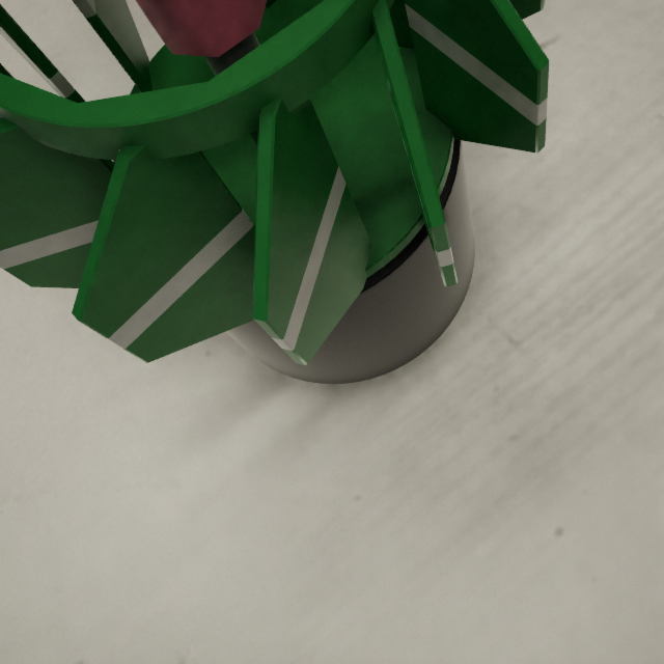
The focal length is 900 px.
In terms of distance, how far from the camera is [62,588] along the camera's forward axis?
22.5 cm

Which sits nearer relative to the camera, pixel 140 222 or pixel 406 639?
pixel 140 222

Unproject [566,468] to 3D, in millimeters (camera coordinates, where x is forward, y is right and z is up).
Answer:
(208, 55, -32)

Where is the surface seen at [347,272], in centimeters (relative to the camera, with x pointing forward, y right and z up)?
(15.2, 0.3, 1.0)

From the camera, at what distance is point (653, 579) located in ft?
0.650

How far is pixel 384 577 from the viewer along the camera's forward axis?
0.210 meters

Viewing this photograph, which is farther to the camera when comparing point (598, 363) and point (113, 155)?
point (598, 363)

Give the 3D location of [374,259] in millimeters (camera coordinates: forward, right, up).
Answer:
(163, 8, 13)

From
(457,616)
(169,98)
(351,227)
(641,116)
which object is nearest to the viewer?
(169,98)

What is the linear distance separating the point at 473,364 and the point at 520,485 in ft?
0.101

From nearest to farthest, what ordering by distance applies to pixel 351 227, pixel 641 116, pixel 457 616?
pixel 351 227 < pixel 457 616 < pixel 641 116

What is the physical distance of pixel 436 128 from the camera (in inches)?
6.61

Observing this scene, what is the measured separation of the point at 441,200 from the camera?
0.170 m

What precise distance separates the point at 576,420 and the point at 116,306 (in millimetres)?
123

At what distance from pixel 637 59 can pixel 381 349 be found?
0.106m

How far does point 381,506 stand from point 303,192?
0.368 ft

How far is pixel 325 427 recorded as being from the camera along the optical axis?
223 millimetres

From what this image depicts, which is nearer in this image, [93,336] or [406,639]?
[406,639]

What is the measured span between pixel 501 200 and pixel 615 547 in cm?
8.9

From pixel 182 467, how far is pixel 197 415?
0.045ft

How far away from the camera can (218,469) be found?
225mm

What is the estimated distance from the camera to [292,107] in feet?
0.359

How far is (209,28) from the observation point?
0.127m
